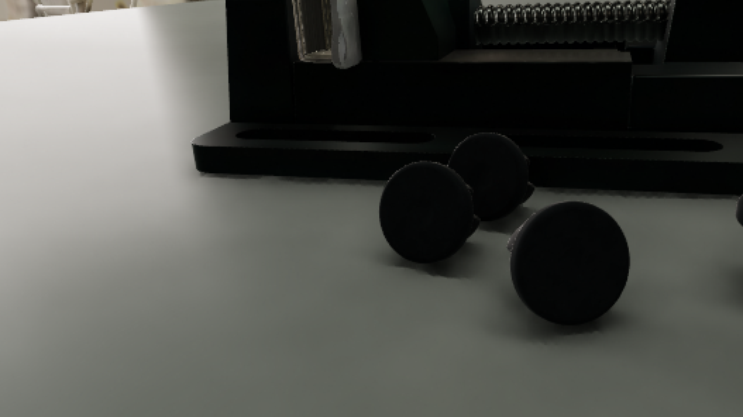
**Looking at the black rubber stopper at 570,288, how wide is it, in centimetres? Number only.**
2

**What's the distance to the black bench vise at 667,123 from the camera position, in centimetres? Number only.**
17

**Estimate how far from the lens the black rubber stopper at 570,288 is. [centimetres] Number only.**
10

